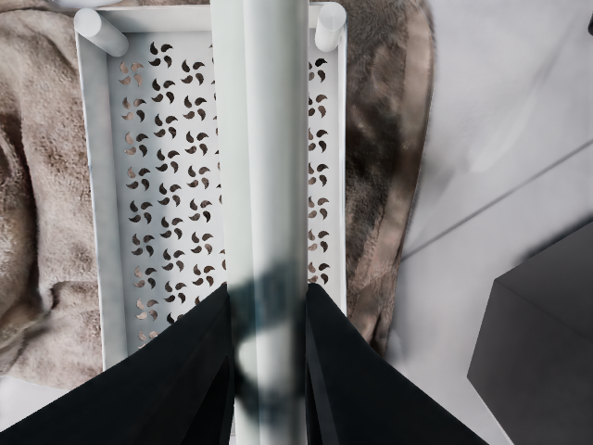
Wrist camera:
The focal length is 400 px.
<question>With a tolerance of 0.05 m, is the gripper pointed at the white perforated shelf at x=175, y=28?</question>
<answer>no</answer>
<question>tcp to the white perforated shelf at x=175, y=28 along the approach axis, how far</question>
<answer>~0.274 m</answer>
